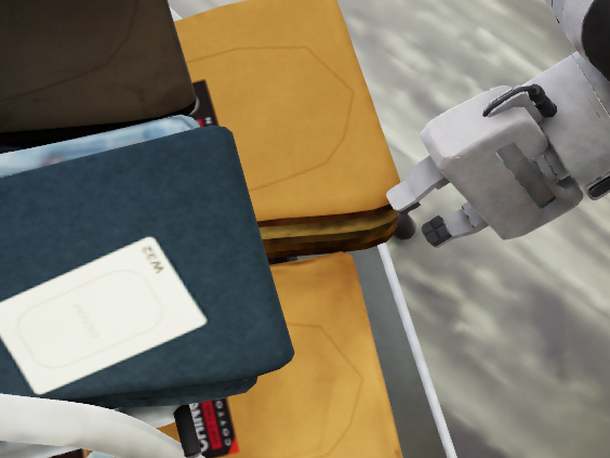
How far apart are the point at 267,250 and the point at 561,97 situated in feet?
0.832

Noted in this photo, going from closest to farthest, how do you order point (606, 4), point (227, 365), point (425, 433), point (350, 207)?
point (227, 365), point (606, 4), point (350, 207), point (425, 433)

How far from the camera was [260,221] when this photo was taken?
1479mm

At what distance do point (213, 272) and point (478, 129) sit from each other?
0.899 ft

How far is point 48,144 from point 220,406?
0.277 metres

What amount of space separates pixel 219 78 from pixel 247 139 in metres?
0.057

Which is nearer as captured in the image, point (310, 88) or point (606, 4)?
point (606, 4)

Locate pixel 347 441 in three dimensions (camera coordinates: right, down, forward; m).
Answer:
(0.031, 0.154, 1.439)

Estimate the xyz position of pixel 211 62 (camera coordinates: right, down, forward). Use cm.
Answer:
(-7.2, -12.8, 152.0)

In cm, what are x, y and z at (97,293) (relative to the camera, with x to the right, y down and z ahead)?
(-12.6, 3.9, 119.7)

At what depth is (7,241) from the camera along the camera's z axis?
3.980 ft

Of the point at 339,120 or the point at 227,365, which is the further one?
the point at 339,120

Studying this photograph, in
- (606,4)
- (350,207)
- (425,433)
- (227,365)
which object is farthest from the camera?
(425,433)

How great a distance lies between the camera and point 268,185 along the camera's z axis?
4.835 ft

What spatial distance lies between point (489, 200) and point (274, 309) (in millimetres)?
330

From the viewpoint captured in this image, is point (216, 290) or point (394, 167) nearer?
point (216, 290)

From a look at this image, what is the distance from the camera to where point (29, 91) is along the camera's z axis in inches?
50.33

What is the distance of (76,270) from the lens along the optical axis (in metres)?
1.203

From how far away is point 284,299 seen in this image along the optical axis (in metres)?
1.487

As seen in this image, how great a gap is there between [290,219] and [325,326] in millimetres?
84

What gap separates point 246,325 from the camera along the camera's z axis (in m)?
1.185

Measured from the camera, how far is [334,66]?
4.987 feet

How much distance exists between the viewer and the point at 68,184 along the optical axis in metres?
1.229
